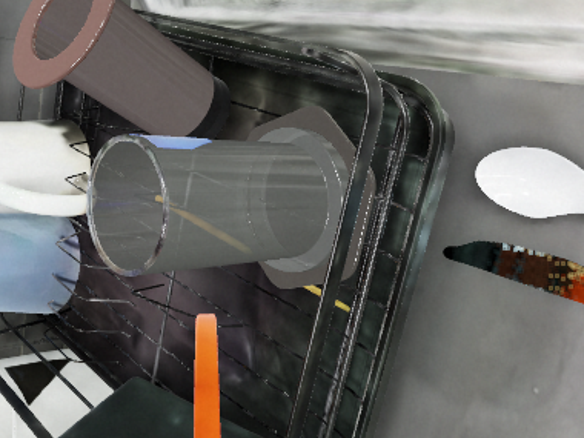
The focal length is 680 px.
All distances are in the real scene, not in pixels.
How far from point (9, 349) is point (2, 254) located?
0.591ft

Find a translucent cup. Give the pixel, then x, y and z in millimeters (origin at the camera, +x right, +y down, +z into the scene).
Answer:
[220, 219], at (-32, 0, 302)

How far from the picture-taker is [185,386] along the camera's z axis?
0.523m

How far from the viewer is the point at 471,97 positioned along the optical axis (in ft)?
1.242

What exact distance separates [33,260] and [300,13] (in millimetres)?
281

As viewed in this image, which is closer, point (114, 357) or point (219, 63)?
point (219, 63)

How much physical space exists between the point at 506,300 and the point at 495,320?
13 millimetres

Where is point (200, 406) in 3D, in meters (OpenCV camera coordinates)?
(-0.021, 0.043, 0.158)

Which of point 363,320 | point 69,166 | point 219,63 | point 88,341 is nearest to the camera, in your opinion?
point 363,320

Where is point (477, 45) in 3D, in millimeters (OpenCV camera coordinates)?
(97, -92, 368)

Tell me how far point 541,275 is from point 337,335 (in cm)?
12.5

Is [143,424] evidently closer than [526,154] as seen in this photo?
No

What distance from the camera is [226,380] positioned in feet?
1.617

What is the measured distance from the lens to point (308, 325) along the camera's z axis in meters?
0.438

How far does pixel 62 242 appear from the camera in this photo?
0.552m

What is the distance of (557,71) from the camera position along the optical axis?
0.344 m

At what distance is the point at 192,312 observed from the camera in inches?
20.37

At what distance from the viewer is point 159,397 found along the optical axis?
1.409 feet
